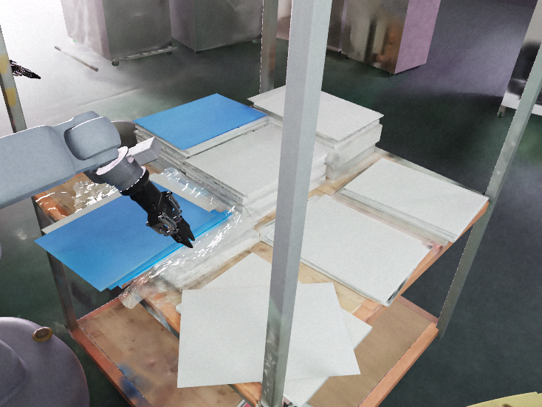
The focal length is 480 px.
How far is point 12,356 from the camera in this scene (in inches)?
55.93

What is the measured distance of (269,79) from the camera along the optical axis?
194.7 centimetres

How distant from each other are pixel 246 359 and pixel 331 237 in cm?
44.3

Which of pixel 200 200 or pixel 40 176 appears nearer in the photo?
pixel 40 176

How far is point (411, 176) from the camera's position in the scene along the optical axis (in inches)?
60.01

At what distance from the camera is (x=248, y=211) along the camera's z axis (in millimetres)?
1295

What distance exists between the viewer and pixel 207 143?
56.09 inches

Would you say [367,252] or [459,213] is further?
[459,213]

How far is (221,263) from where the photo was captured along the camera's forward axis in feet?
3.842

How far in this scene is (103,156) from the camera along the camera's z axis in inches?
33.20

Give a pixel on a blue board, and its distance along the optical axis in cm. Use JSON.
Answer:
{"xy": [211, 108], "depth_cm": 161.5}

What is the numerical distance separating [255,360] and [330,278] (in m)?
0.305

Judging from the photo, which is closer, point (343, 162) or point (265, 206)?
point (265, 206)

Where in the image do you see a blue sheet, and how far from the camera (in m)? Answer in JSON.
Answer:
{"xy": [93, 245], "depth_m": 1.117}

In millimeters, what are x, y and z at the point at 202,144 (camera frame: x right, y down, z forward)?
(-203, -175, 1412)

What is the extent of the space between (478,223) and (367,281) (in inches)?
23.48

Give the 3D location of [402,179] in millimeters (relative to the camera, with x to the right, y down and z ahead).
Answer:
(417, -77, 1507)

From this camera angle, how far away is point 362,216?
1346mm

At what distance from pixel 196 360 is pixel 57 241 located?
1.504ft
